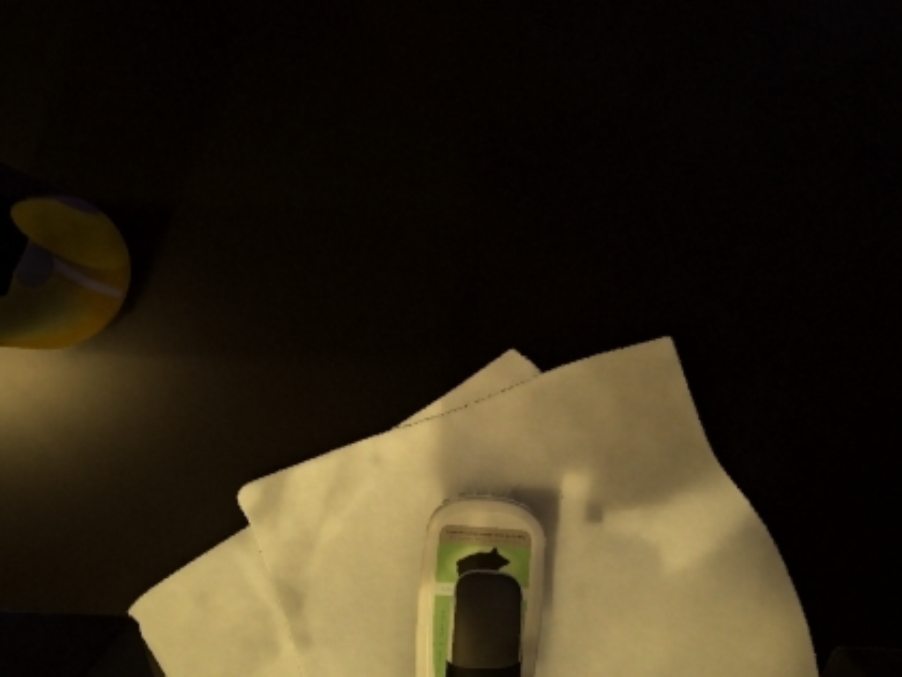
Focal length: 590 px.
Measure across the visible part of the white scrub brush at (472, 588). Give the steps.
Real span ≈ 3.8 cm
Opposite edges: (420, 586), (544, 591)
Span in pixels = √((544 - 420)² + (591 - 586)²) = 124 px
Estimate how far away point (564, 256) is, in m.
0.222
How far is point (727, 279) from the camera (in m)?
0.223
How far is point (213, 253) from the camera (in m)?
0.219
